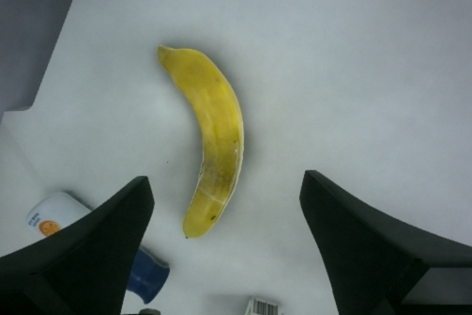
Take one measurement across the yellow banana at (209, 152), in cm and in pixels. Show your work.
Physical size ≈ 13.6 cm
Edges: (194, 50), (219, 218)
Size in the image = √((219 − 194)² + (218 − 50)²) = 170 px
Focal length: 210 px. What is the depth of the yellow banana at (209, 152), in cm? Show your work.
Depth = focal length × physical size ÷ size in the image = 210 × 13.6 ÷ 170 = 16.8 cm
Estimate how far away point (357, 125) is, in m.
0.158
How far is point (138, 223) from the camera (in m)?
0.106
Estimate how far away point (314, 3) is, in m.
0.130
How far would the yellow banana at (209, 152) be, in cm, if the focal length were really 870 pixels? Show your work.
Depth = focal length × physical size ÷ size in the image = 870 × 13.6 ÷ 170 = 69.6 cm
